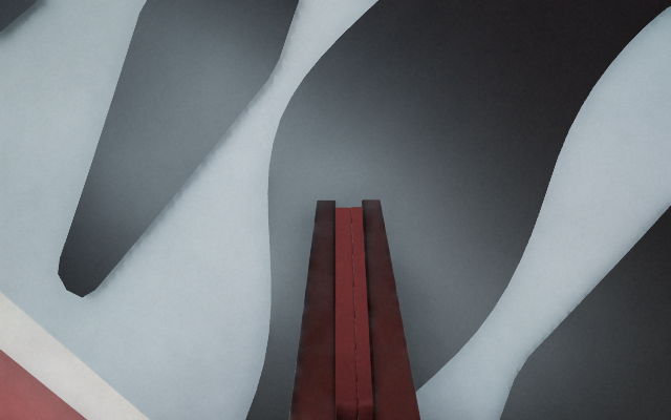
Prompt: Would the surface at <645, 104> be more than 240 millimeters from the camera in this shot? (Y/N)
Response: N

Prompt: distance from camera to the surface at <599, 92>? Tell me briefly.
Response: Estimated at 153 millimeters.

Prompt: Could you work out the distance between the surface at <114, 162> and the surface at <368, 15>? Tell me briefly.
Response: Around 76 millimeters.

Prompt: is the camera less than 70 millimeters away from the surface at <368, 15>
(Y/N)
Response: N

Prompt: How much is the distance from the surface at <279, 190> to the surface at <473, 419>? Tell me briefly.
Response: 75 millimeters or so.

